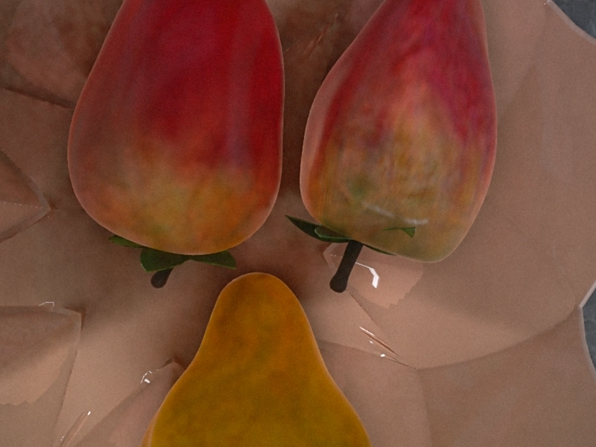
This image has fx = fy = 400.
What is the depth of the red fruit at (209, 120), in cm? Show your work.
Actual size ≈ 4.8 cm
Endpoints: (73, 116), (283, 123)
Size in the image = √((283 − 73)² + (123 − 116)²) = 210 px
Depth = focal length × actual size ÷ size in the image = 400 × 4.8 ÷ 210 = 9.1 cm
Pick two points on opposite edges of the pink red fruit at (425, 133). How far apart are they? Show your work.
Actual size ≈ 4.6 cm
Endpoints: (312, 106), (496, 150)
Size in the image = √((496 − 312)² + (150 − 106)²) = 189 px
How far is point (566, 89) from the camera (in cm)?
11.3
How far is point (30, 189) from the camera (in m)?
0.12
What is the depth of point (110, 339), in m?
0.13
